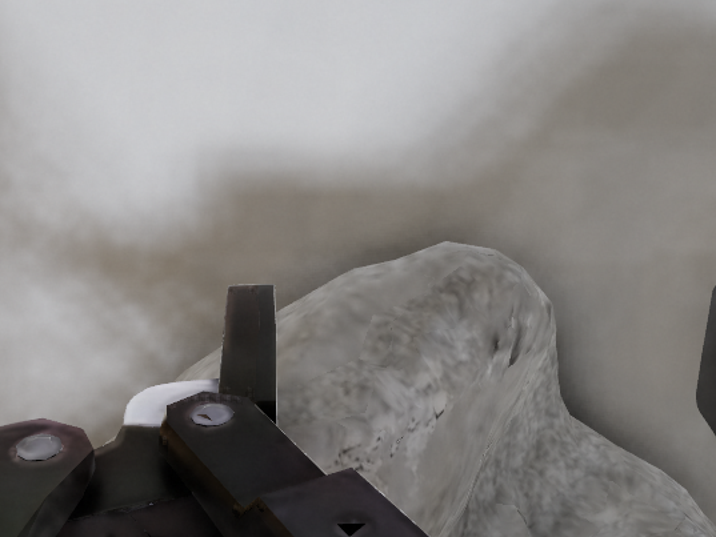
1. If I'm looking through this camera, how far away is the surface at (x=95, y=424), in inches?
9.1 inches
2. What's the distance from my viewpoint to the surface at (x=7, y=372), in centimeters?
22.7 centimeters
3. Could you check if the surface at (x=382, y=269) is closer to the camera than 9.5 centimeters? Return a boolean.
false
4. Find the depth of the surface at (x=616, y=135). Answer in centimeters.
23.8 centimeters
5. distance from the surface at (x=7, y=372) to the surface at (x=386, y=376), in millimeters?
93 millimeters
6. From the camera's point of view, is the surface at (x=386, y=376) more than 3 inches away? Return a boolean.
true
